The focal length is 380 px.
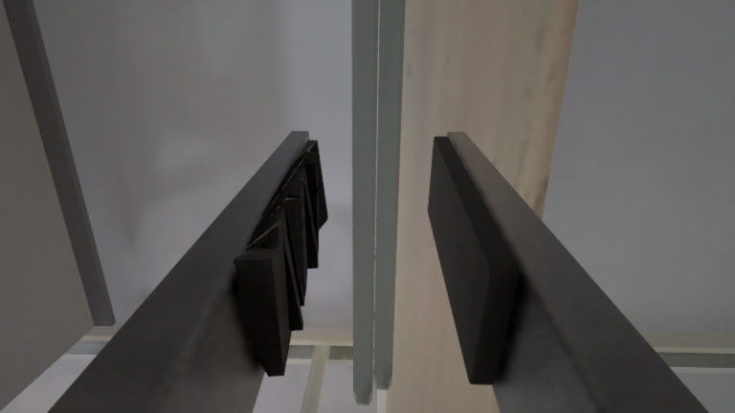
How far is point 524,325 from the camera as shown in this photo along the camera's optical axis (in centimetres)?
3.9

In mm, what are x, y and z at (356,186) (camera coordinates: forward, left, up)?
(74, 2, 4)

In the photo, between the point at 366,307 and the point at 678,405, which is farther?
the point at 366,307

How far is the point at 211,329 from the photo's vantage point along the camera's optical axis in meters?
0.04

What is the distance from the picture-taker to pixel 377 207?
0.08m

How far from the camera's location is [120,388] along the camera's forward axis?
2.7cm

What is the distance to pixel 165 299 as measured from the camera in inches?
1.39

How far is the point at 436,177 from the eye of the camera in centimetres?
7.7

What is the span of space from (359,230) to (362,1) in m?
0.04

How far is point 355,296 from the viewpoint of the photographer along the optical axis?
0.08 metres

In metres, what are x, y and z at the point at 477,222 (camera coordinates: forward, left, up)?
(0.049, -0.014, -0.002)

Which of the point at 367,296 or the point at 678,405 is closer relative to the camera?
the point at 678,405

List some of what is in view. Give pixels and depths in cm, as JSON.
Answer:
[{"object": "flat panel", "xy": [365, 137], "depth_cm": 7.1}]

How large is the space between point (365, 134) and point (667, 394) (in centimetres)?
5.6

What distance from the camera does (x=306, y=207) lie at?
66mm

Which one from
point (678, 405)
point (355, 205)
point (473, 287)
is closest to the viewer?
point (678, 405)

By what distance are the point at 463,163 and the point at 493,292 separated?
0.03 m

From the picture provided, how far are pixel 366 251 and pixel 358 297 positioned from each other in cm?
1.1
